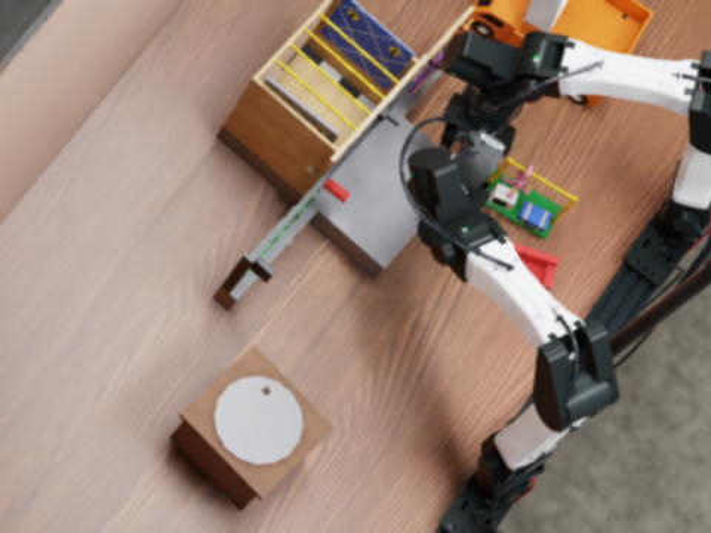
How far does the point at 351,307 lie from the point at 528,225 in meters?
0.292

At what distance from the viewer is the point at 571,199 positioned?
12.874ft

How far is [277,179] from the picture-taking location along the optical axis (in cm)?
390.4

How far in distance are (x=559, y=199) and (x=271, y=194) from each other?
43.3 cm

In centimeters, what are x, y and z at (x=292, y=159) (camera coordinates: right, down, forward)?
(-8.7, -14.8, 382.7)

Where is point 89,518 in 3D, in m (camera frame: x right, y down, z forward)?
(-0.356, 0.338, 3.706)

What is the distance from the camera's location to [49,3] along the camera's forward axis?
4645mm

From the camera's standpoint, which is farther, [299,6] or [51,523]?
[299,6]

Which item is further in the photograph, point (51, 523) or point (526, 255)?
point (526, 255)

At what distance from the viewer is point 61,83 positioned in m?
3.350

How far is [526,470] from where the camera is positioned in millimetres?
3701

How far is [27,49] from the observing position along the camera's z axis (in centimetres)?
289.6

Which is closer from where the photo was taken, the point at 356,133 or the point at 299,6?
the point at 356,133

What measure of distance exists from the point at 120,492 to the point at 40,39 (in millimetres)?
966

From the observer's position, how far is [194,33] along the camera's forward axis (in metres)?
3.973

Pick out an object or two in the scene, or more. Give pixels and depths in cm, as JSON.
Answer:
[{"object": "grey slab", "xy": [354, 225], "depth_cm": 388.6}, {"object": "green toy platform", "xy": [556, 210], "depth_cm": 402.2}, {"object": "desk", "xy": [264, 477], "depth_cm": 366.8}, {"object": "flat round disc", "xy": [259, 438], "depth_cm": 367.9}]

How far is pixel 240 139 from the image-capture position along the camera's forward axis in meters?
3.887

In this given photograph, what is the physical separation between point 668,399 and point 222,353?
1227mm
